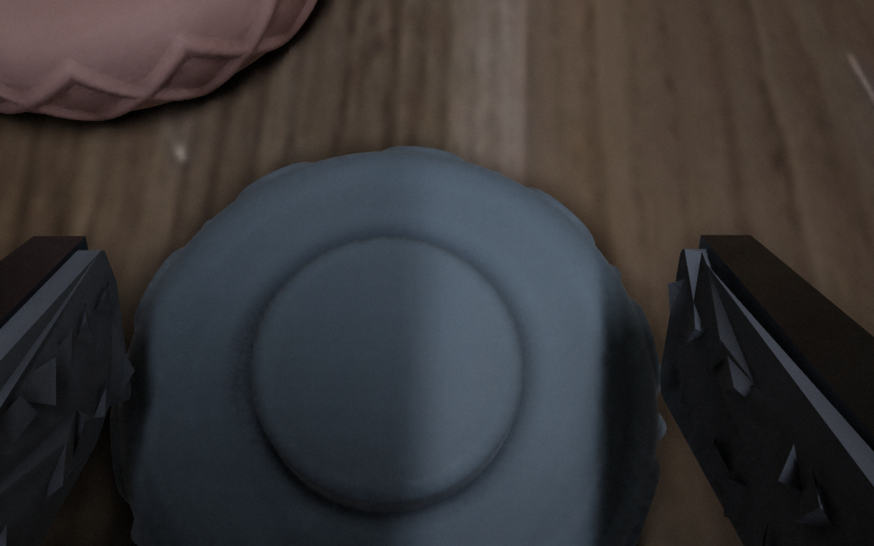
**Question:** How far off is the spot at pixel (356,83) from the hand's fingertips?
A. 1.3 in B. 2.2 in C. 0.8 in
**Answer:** B.

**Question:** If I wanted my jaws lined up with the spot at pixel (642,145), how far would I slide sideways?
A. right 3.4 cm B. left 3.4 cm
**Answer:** A.

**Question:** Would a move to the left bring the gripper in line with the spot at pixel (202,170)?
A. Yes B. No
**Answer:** A.

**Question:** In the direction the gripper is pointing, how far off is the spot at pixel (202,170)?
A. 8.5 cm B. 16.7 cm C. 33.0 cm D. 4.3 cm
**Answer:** D.

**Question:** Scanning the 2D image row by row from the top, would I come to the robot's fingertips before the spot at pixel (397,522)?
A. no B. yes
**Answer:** B.

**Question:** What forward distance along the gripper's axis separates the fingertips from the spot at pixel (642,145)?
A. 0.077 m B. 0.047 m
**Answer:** B.

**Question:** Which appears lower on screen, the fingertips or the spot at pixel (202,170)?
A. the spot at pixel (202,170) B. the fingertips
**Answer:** B.

